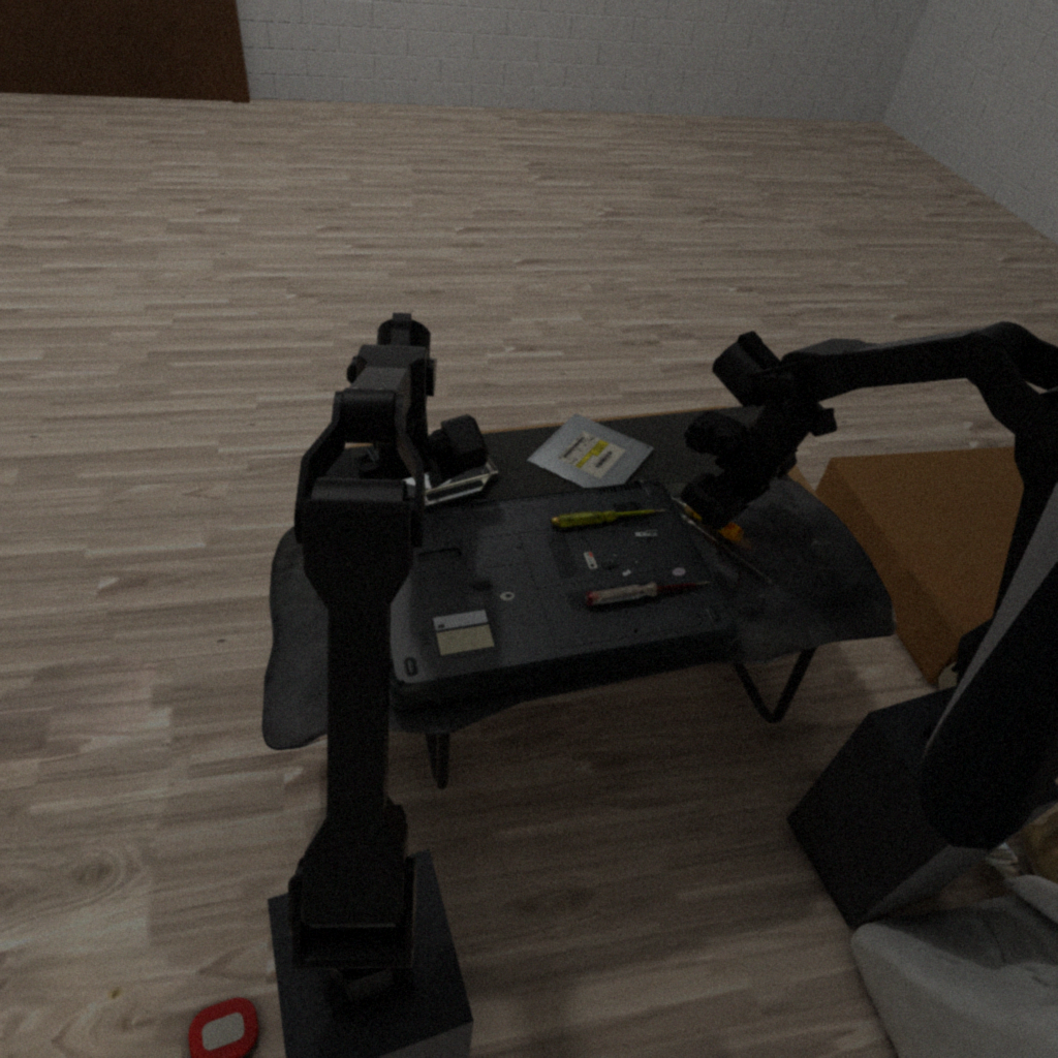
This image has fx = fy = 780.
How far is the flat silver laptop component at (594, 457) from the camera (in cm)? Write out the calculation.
Real size ~ 12.9 cm
Opposite edges: (549, 438), (632, 474)
Apparent size = sqrt((632 - 549)**2 + (474 - 438)**2) = 90 px
Distance = focal length * real size / apparent size = 780 * 12.9 / 90 = 111.8 cm
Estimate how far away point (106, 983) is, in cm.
83.1
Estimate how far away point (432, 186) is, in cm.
238.4
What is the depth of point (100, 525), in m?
1.287
